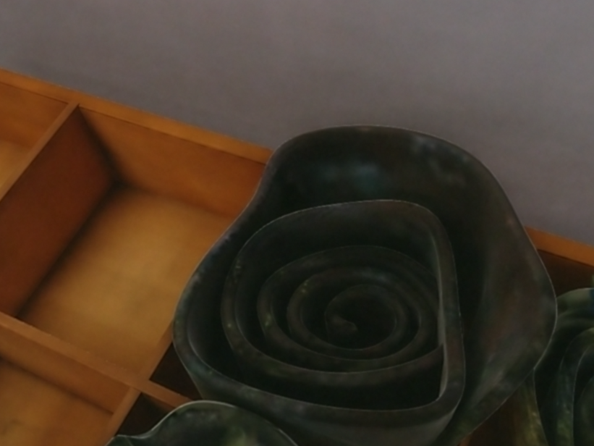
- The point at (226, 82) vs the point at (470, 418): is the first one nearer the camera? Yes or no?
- no
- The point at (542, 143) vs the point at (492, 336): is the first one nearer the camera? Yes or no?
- no
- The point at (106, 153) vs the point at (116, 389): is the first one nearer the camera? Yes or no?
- no
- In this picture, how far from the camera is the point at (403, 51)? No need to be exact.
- 23 centimeters
